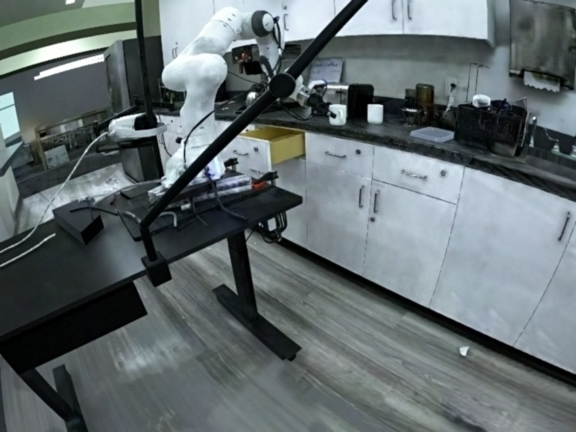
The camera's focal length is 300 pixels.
camera-to-cabinet door near (x=399, y=258) distance	4.3 ft
depth of pixel (x=121, y=223)	2.7 ft
depth order pixel (x=331, y=275) vs pixel (x=430, y=263) - farther	pixel (x=331, y=275)
Euclidean pixel (x=381, y=217)–the cabinet door near (x=399, y=258)	0.7 ft
